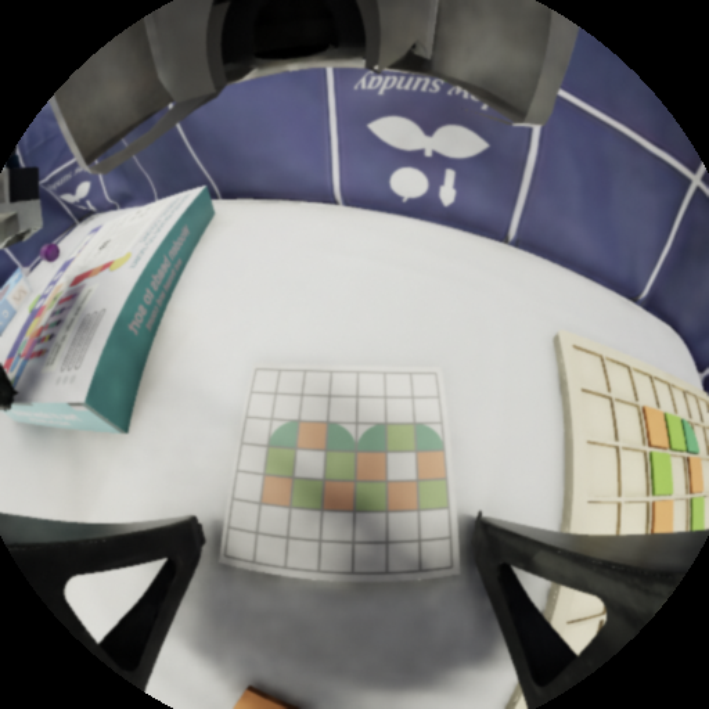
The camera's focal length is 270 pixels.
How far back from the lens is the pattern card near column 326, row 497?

91 mm

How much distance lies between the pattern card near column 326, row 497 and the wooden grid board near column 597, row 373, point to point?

159 mm

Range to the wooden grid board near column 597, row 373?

115 mm

